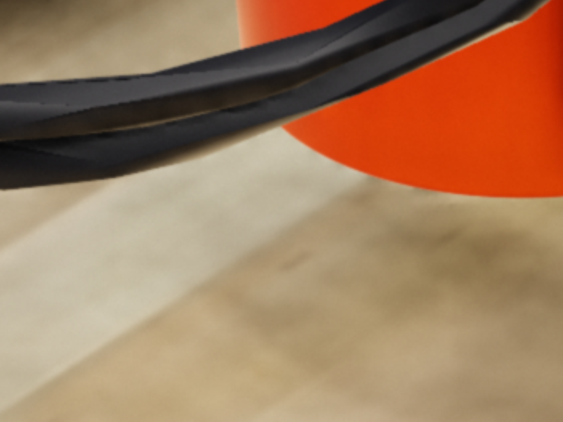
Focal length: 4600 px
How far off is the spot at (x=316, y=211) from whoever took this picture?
It's 61.4 centimeters away.
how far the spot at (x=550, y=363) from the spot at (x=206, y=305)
Close to 4.7 centimeters.
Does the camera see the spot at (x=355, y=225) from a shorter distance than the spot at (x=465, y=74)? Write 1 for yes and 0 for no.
0
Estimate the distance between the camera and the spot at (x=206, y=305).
59.6 centimeters or so.
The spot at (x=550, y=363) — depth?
The depth is 58.2 centimeters.
